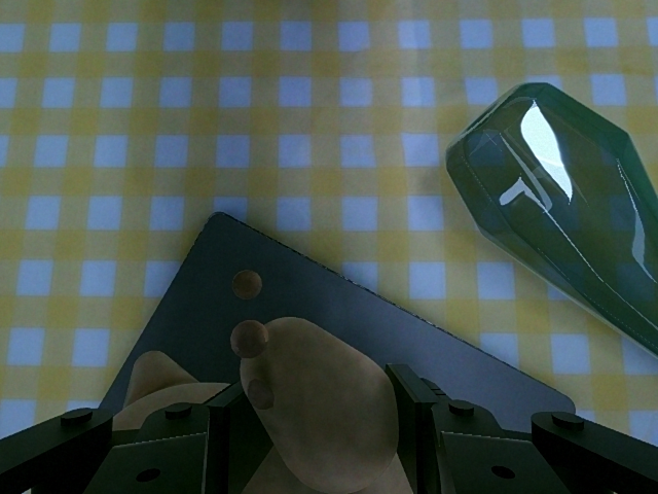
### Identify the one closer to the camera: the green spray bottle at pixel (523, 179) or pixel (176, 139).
The green spray bottle at pixel (523, 179)

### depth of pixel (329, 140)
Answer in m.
0.268 m

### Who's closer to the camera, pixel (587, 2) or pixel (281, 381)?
Pixel (281, 381)

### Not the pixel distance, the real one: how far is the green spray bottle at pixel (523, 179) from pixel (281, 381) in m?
0.172 m

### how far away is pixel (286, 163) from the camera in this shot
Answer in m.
0.266 m

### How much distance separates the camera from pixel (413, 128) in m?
0.267 m

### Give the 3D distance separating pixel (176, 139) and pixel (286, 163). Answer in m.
0.100 m

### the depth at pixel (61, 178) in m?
0.270 m

